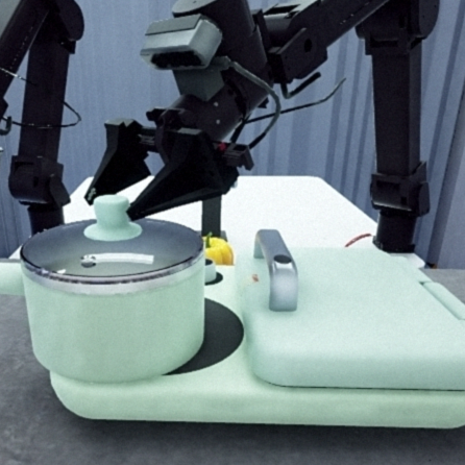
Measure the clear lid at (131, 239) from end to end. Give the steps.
Actual size ≈ 15.4 cm
Edge pixels: (28, 239), (203, 239)
Size in the image = 203 − 28 = 175 px
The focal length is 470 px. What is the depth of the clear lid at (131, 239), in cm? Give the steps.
Depth = focal length × actual size ÷ size in the image = 470 × 15.4 ÷ 175 = 41.4 cm
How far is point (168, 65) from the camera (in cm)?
39.6
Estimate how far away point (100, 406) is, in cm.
37.7
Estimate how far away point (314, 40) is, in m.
0.460
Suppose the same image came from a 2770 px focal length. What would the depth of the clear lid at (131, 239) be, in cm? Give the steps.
Depth = focal length × actual size ÷ size in the image = 2770 × 15.4 ÷ 175 = 243.8 cm
